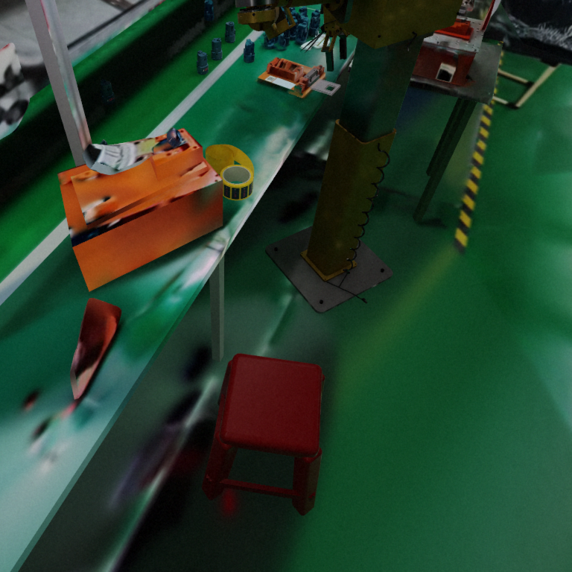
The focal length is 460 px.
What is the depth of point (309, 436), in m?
1.24
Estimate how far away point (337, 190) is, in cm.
177.3
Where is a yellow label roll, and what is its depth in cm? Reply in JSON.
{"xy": [222, 152], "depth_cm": 145.2}
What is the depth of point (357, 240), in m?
2.02
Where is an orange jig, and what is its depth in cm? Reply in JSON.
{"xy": [296, 72], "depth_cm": 173.4}
